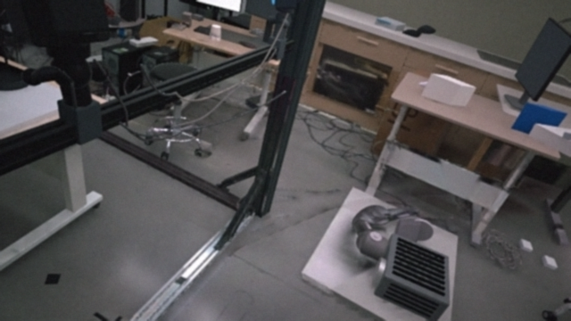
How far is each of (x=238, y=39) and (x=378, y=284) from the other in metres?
1.858

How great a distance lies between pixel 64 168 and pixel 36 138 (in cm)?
104.5

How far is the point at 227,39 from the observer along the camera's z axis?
8.202 ft

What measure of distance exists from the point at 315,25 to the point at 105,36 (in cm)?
101.3

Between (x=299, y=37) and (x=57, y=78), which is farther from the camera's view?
(x=299, y=37)

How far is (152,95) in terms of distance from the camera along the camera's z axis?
82.6 centimetres

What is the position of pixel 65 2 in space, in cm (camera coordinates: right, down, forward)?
(-32.8, -23.6, 53.4)

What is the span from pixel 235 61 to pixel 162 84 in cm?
30.8

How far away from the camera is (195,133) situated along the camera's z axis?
2.531m

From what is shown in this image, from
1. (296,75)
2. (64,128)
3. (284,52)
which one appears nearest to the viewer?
(64,128)

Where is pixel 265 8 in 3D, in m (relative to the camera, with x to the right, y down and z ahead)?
(-0.139, -1.054, 2.483)

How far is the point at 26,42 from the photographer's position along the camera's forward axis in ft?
1.836

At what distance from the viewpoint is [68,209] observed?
1657 mm

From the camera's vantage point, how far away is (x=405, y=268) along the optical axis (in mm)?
1675

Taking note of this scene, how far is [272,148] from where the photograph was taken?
178.0 centimetres

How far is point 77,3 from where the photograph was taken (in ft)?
1.794

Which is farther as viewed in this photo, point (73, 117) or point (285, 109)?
point (285, 109)

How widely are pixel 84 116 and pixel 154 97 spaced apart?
0.191 m

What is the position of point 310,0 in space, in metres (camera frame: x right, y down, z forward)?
(0.099, -0.627, 1.402)

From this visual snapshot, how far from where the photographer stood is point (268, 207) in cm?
205.0

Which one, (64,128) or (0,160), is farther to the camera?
(64,128)

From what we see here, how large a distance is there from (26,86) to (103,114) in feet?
3.241

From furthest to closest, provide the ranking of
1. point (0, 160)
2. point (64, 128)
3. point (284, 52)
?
point (284, 52), point (64, 128), point (0, 160)
